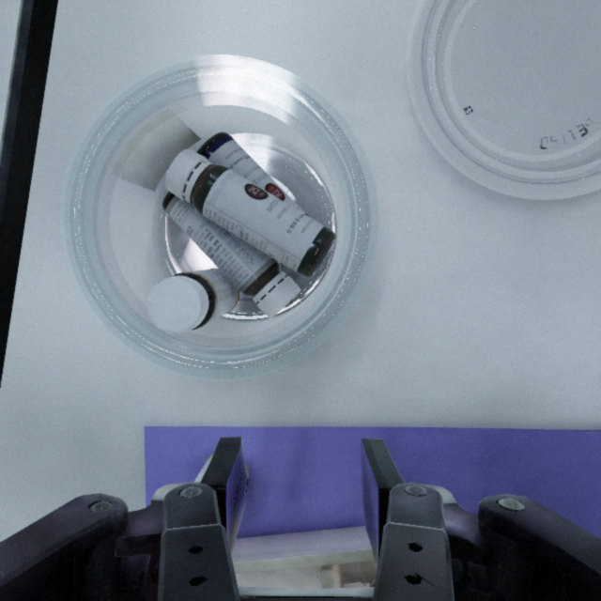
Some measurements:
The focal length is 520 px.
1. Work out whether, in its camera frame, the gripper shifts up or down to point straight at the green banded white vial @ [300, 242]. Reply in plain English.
Judging by the wrist camera, the tool tip reaches alignment with the green banded white vial @ [300, 242] by moving up.
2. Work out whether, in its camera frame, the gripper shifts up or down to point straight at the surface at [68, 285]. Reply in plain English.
Judging by the wrist camera, the tool tip reaches alignment with the surface at [68, 285] by moving up.
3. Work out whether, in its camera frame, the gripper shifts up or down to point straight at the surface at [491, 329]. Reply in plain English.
Judging by the wrist camera, the tool tip reaches alignment with the surface at [491, 329] by moving up.
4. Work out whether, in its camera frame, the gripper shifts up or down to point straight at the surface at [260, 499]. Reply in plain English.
Judging by the wrist camera, the tool tip reaches alignment with the surface at [260, 499] by moving down.
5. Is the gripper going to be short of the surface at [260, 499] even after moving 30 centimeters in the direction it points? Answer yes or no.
no
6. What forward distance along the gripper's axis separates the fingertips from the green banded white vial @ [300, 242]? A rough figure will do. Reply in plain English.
The approach depth from the fingertips to the green banded white vial @ [300, 242] is about 6 centimeters.
